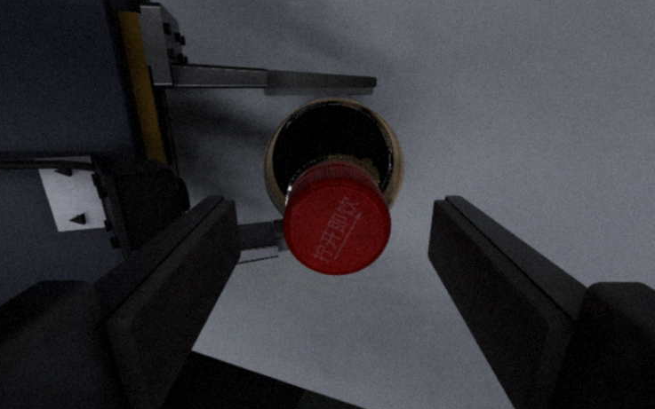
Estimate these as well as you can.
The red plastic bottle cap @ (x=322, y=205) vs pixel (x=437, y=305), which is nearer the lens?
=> red plastic bottle cap @ (x=322, y=205)
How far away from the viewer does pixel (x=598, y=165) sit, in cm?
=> 24.2
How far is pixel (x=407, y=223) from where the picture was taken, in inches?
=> 10.2
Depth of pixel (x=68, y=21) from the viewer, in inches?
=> 3.9
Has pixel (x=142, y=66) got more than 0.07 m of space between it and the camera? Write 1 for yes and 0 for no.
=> 1
